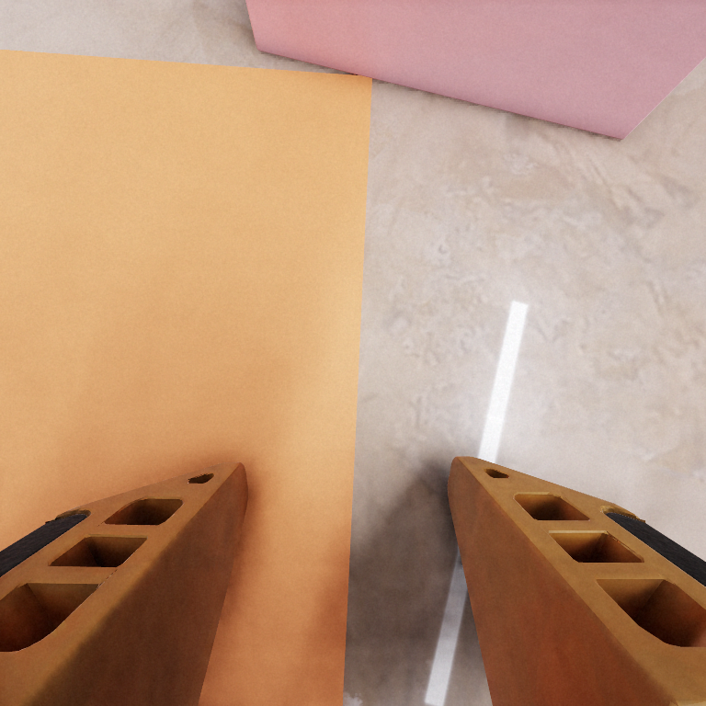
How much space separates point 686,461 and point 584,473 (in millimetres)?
33

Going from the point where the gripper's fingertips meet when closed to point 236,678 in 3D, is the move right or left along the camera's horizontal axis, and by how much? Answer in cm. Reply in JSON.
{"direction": "left", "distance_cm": 3.0}

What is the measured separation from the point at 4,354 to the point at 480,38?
0.579ft

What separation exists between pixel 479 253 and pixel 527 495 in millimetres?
78

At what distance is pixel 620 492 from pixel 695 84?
0.524 feet

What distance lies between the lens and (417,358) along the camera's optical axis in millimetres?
106

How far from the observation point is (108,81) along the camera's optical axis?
0.122 m

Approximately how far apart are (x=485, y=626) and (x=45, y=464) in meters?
0.122

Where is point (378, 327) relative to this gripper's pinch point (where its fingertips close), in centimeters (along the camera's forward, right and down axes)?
(1.3, 0.8, -4.4)

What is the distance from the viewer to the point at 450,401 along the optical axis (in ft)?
0.341

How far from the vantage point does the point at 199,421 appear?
0.100m

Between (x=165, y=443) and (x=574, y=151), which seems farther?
(x=574, y=151)

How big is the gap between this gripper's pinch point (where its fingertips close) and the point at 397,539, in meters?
0.021

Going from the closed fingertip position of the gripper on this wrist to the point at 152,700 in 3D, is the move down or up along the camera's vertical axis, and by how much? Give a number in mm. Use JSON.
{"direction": "down", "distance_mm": 18}

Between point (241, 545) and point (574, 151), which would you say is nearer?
point (241, 545)

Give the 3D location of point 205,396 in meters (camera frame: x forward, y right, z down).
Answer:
(0.101, -0.045, 0.013)

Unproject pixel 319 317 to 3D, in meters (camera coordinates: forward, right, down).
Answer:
(0.107, -0.011, -0.011)

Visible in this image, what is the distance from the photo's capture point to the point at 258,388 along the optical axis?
10.2 centimetres

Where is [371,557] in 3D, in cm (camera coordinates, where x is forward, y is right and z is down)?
(9.5, 0.5, 5.8)

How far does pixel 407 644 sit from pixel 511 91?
17.8 cm

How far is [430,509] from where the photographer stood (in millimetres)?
98

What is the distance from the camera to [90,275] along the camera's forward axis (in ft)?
0.353

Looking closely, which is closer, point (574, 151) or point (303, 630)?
point (303, 630)

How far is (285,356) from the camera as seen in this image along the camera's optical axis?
104mm

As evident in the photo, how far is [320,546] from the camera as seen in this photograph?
94 mm
